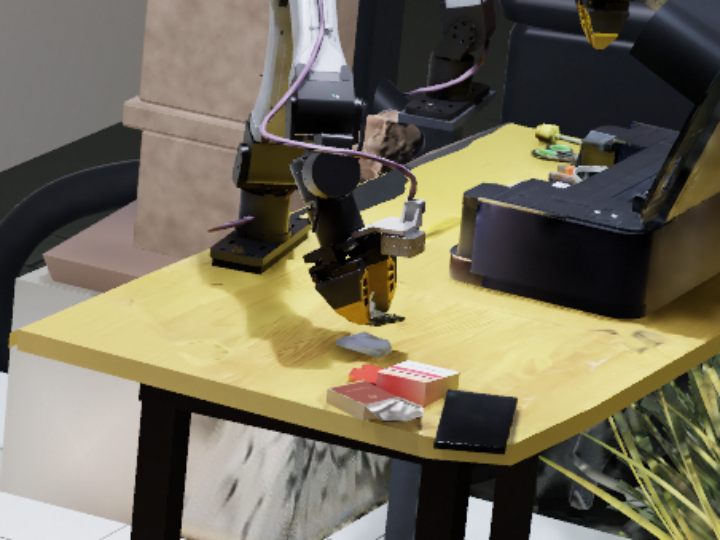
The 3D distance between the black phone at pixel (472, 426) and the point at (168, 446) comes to 0.44 m.
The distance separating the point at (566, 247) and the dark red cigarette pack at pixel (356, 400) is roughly 0.52 m.
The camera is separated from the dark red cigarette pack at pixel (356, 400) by 4.49 m.
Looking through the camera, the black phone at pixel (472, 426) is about 4.47 m away.
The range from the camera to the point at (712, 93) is 4.81 m.
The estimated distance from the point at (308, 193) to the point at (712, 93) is 0.51 m.
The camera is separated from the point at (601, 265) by 4.90 m.
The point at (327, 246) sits 4.68 m from the camera.
